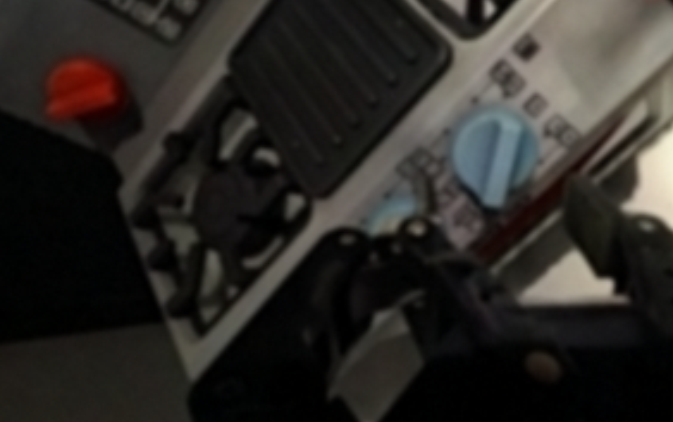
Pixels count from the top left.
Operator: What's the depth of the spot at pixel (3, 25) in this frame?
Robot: The camera is 11.8in from the spot at pixel (3, 25).
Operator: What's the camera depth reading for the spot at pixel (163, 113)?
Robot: Approximately 13.0in.
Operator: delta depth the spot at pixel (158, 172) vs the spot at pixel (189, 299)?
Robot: 2.0in farther.
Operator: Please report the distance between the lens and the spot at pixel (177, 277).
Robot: The camera is 12.4in from the spot at pixel (177, 277).
